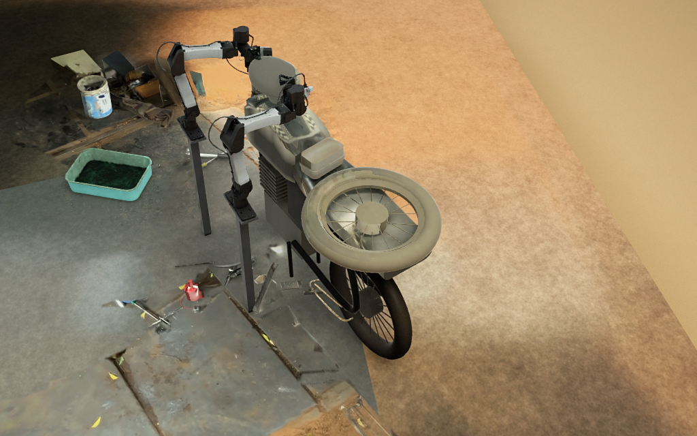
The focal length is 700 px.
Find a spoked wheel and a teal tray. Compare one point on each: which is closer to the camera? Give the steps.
Spoked wheel: at (399, 185), depth ≈ 302.1 cm
Teal tray: at (87, 175), depth ≈ 436.3 cm
Comparison: 302.1 < 436.3
Answer: spoked wheel
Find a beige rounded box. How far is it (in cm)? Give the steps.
Location: (325, 156)
Opposite edges: (301, 170), (342, 145)
Span in pixels = sqrt((342 - 301)^2 + (170 - 145)^2) = 48 px
Physical span ≈ 21.4 cm
Depth = focal length * physical span / span in pixels = 700 * 21.4 / 48 = 312.1 cm
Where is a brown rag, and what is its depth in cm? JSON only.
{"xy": [152, 116], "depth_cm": 476.5}
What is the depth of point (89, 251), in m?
3.934
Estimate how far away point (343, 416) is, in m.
3.286
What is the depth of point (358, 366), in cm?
348.1
